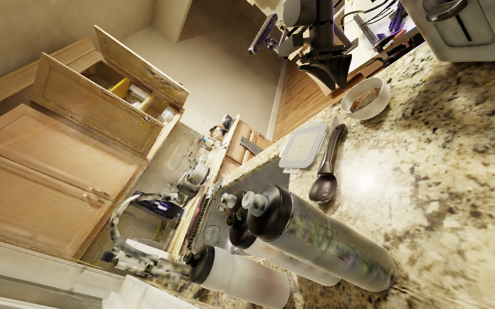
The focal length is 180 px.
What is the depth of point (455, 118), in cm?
32.0
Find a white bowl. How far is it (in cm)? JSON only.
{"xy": [364, 114], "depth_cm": 44.1}
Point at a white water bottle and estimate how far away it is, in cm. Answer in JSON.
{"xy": [220, 267], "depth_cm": 33.5}
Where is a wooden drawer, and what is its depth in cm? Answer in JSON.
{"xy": [234, 149], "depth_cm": 169.0}
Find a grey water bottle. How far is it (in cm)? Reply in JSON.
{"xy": [367, 261], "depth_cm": 24.8}
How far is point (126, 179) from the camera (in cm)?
138.0
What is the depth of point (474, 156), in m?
0.275
